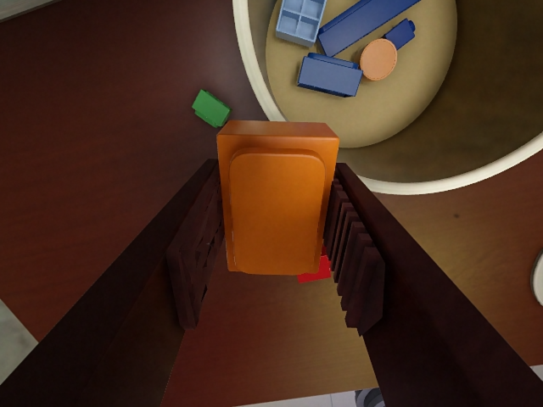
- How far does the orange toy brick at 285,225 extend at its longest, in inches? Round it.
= 2
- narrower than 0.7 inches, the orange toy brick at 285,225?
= no
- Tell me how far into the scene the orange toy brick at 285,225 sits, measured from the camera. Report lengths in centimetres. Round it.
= 7
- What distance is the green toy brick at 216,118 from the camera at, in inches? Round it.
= 9
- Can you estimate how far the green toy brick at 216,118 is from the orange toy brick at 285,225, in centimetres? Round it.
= 19
